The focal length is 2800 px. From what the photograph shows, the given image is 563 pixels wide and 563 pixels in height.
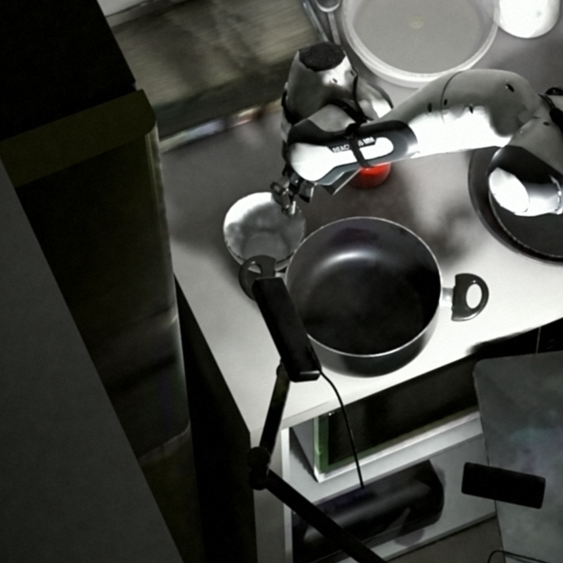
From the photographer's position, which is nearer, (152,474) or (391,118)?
(391,118)

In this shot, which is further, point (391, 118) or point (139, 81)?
point (139, 81)

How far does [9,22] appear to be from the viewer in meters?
3.667

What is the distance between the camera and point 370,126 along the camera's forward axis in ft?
13.159

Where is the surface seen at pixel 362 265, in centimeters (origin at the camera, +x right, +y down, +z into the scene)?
(12.8, -2.6, 444.8)

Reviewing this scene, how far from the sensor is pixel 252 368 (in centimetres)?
436.8

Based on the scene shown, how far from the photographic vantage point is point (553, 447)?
4.247 metres

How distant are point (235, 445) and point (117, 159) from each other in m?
1.020

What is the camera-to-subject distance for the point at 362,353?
14.350 ft

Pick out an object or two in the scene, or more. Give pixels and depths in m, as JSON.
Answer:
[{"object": "clear plastic bowl", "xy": [422, 34], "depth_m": 4.634}, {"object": "black pot", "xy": [349, 299], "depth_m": 4.419}]

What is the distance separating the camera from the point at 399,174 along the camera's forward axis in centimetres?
453.0

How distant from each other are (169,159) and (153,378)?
529 millimetres

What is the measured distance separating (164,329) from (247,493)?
623 mm

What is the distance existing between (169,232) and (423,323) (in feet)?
1.436

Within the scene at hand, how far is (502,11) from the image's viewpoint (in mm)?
4623

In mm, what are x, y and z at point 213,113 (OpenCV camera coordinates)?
(-111, -275, 4583)

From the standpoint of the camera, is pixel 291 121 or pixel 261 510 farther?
pixel 261 510

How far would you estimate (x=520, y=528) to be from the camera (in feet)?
13.727
